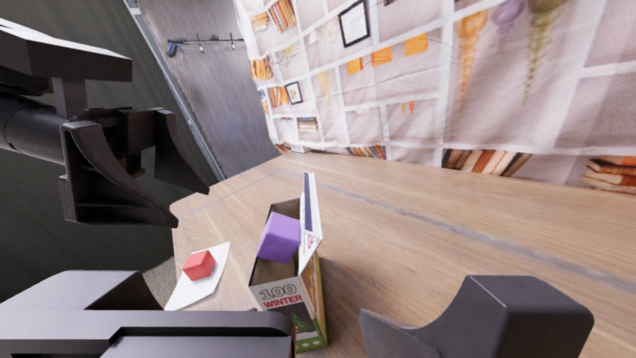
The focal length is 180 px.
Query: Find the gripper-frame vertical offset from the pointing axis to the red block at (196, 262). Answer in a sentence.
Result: The up/down offset of the red block at (196, 262) from the tool axis, in the gripper frame, is 5.3 inches down.
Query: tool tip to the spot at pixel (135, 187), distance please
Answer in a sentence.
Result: The distance from the fingertips to the spot at pixel (135, 187) is 8.0 inches.
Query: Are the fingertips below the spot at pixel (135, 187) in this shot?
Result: Yes.
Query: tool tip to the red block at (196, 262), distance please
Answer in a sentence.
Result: The distance from the fingertips to the red block at (196, 262) is 14.4 inches.
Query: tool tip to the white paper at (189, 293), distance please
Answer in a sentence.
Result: The distance from the fingertips to the white paper at (189, 293) is 14.8 inches.
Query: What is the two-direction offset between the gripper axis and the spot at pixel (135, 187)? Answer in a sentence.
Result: Aligning the claw with the spot at pixel (135, 187) in the tool frame takes 6.9 inches left and 3.0 inches up.
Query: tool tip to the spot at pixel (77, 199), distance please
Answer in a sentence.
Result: The distance from the fingertips to the spot at pixel (77, 199) is 9.1 inches.
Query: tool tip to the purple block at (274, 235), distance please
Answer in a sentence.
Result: The distance from the fingertips to the purple block at (274, 235) is 3.6 inches.
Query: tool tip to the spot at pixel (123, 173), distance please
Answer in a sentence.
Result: The distance from the fingertips to the spot at pixel (123, 173) is 8.4 inches.
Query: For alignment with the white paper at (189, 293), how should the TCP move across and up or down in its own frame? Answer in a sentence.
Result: Aligning the claw with the white paper at (189, 293) in the gripper frame takes 9.9 inches left and 7.4 inches down.
